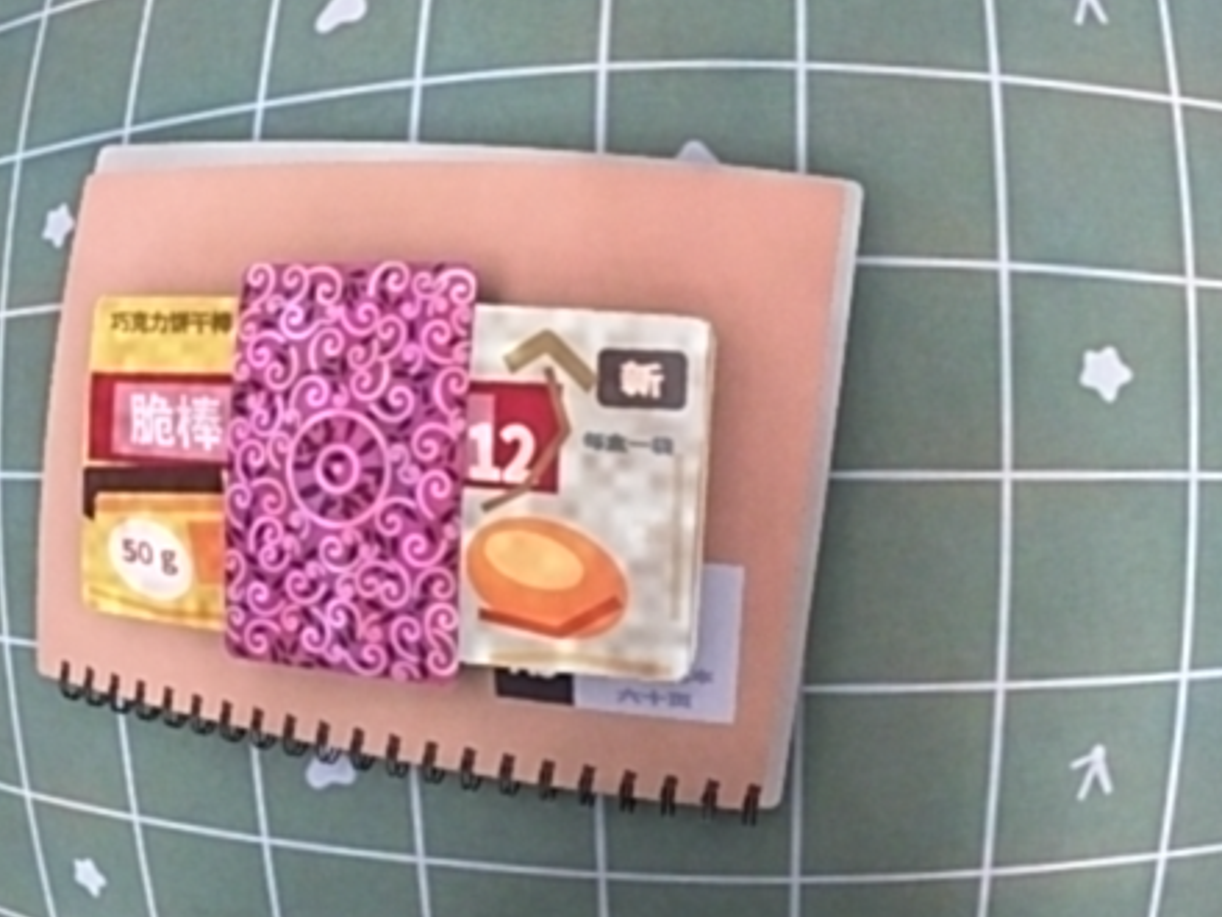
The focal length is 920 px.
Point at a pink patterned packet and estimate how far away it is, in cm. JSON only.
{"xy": [331, 501], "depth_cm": 18.3}
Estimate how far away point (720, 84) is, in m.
0.210
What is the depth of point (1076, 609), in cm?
21.2
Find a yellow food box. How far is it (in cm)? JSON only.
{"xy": [576, 509], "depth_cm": 18.4}
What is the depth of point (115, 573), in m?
0.186
